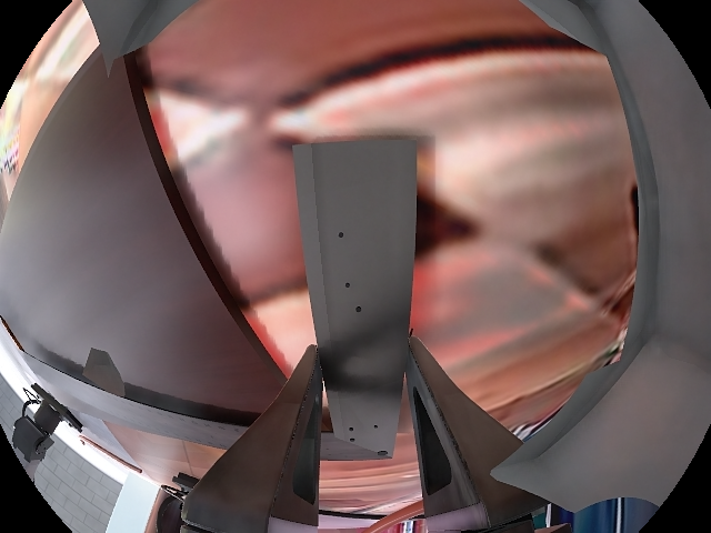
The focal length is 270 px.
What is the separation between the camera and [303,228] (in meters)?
0.073

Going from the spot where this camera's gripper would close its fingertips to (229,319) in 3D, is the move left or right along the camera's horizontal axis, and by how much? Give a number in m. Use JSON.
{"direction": "left", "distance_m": 0.052}

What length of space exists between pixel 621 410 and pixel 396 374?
96 millimetres

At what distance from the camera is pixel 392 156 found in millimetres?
65

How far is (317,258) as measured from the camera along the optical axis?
77 millimetres

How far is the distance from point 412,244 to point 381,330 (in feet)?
0.105

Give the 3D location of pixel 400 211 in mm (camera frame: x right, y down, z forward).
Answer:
(12, -15, 71)

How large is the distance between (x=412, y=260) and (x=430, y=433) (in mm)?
63

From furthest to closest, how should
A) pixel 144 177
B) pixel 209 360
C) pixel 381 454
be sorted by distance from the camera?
pixel 381 454, pixel 209 360, pixel 144 177

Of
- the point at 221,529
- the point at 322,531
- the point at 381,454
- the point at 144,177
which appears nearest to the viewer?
the point at 221,529

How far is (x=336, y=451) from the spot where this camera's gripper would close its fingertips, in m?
0.080

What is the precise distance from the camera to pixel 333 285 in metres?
0.081

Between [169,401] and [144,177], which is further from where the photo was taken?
[169,401]

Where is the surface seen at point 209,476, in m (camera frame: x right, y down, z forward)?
(-0.031, 0.044, 0.038)

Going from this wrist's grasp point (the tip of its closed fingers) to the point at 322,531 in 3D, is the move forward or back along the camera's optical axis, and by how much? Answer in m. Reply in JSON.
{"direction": "forward", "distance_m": 0.347}

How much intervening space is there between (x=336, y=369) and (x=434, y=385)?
1.62 inches

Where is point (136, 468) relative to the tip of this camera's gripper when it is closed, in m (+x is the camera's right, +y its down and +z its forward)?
(-0.538, 0.458, 0.255)

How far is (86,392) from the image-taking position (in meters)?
0.128

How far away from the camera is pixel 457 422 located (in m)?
0.054

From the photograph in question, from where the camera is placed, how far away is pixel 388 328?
0.088m

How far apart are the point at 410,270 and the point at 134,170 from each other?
0.331 ft

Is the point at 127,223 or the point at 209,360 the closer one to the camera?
the point at 127,223

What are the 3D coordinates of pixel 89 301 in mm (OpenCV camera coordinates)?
(-151, 20, 97)

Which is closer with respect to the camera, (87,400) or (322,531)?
(87,400)

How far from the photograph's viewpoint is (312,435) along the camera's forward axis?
0.083 m

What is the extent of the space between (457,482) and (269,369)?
90mm

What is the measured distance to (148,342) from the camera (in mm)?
107
